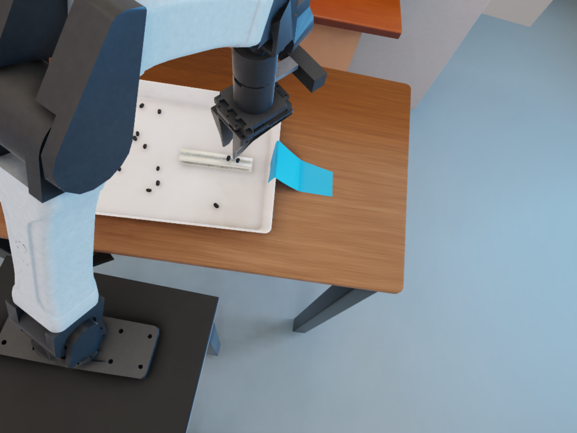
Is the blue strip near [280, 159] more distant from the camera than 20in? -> yep
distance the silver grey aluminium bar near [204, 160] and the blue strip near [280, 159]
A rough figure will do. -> 5in
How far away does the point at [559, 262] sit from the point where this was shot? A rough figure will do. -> 60in
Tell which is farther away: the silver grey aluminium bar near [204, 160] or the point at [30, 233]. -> the silver grey aluminium bar near [204, 160]
